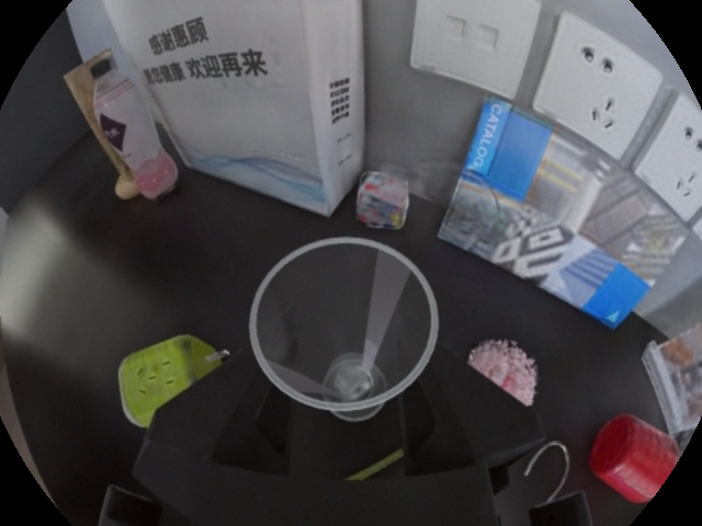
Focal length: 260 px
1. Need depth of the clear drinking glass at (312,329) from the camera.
10.3cm
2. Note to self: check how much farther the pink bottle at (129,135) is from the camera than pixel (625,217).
5.9cm
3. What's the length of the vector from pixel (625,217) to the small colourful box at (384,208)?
23.5cm
